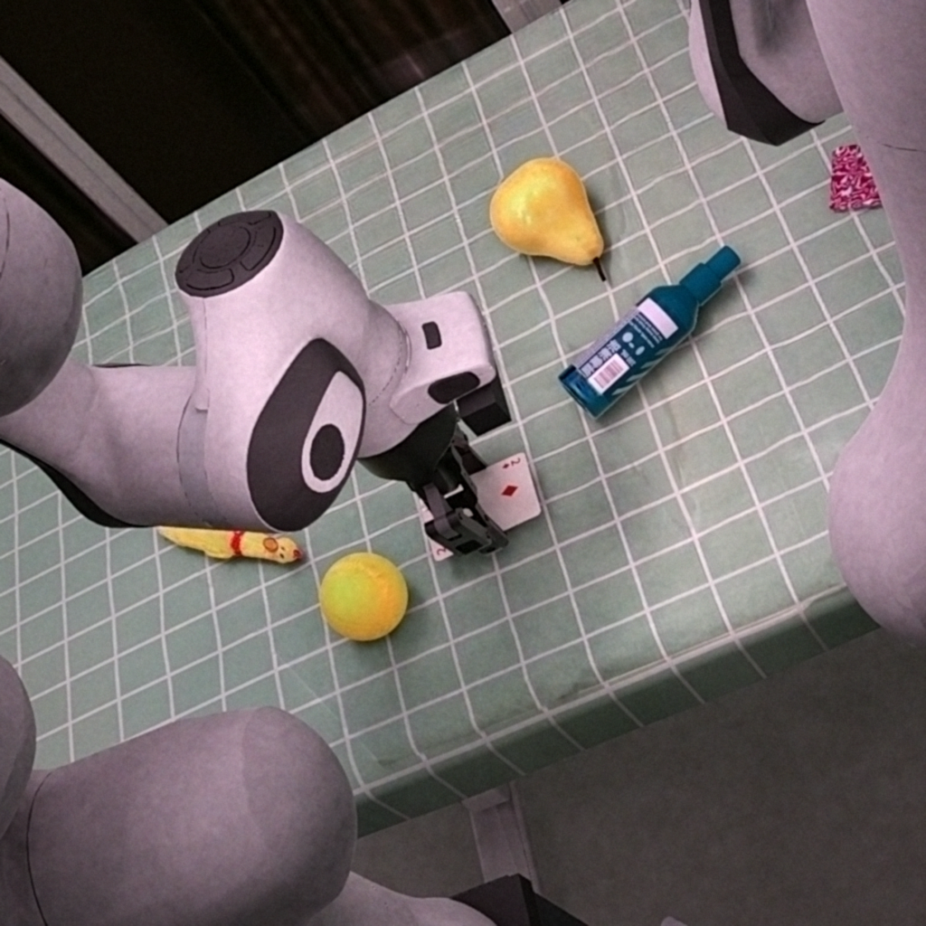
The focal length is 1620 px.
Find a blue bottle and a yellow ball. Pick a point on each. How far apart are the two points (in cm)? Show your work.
Blue bottle: at (607, 364), depth ≈ 115.9 cm
Yellow ball: at (377, 594), depth ≈ 114.2 cm
Gap in the image plane ≈ 23.0 cm
Depth gap = 115.9 - 114.2 = 1.7 cm
Total distance = sqrt(gap in the image plane^2 + depth gap^2) = sqrt(23.0^2 + 1.7^2) = 23.1 cm
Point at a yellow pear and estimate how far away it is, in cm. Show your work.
Location: (550, 215)
Opposite edges: (496, 190), (597, 227)
Span in the image = sqrt((597 - 496)^2 + (227 - 190)^2) = 108 px
Real span ≈ 8.3 cm
Distance from the camera = focal length * real span / span in the image = 1620 * 8.3 / 108 = 124.5 cm
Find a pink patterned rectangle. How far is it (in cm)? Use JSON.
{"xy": [842, 200], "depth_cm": 118.2}
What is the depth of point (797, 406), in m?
1.123
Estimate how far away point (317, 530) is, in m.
1.262
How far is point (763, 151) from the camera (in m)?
1.240
